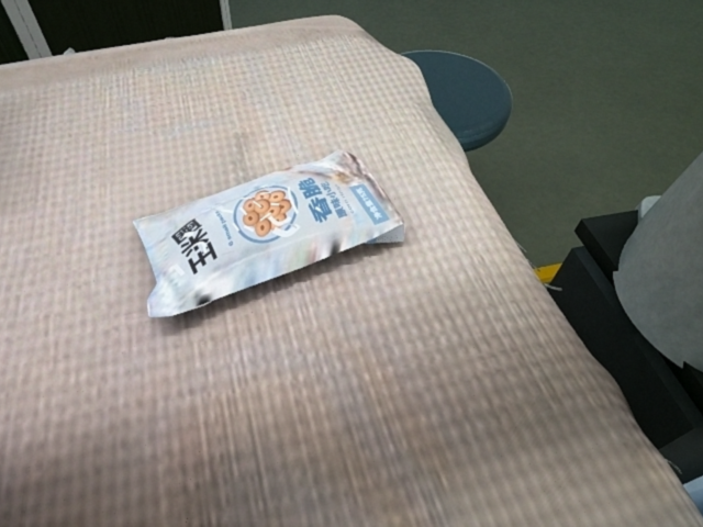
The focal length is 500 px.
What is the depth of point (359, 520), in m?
0.266
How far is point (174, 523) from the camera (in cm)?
26.8
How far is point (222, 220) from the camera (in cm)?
35.5
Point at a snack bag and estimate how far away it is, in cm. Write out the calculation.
Location: (230, 254)
Edge pixels: (151, 266), (384, 191)
Size in the image = √((384 − 151)² + (266 − 191)²) = 245 px
Physical size ≈ 17.8 cm
Depth = focal length × physical size / size in the image = 500 × 17.8 / 245 = 36.3 cm
